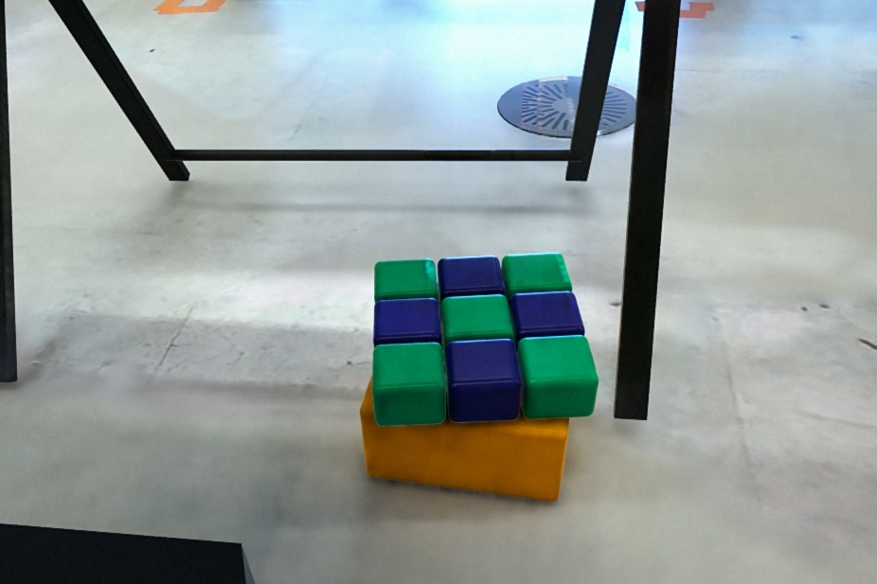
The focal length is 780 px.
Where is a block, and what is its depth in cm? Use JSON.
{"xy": [455, 370], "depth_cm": 62.7}
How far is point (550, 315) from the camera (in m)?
0.675
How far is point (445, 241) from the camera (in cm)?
101.9
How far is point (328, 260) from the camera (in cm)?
99.7
